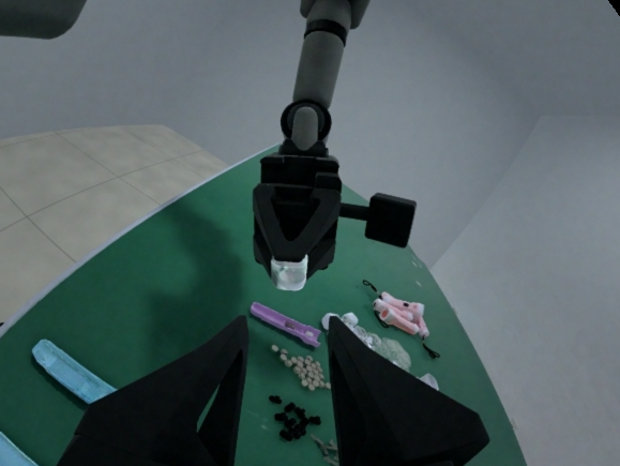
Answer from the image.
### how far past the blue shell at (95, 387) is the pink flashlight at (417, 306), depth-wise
37 cm

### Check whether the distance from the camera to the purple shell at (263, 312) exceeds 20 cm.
Yes

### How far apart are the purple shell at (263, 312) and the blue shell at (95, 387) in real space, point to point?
20 cm

